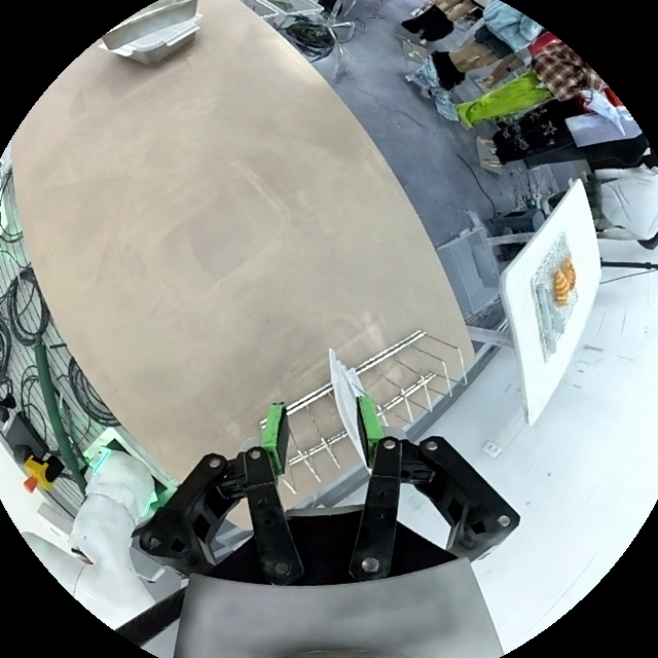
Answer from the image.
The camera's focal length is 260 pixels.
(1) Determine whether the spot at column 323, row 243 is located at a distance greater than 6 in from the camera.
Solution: yes
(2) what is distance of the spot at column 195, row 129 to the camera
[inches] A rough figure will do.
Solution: 10 in
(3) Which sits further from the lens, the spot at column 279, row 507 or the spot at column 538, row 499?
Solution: the spot at column 538, row 499
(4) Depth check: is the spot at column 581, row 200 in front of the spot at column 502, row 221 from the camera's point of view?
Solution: yes
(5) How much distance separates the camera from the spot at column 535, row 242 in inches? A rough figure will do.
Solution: 21 in
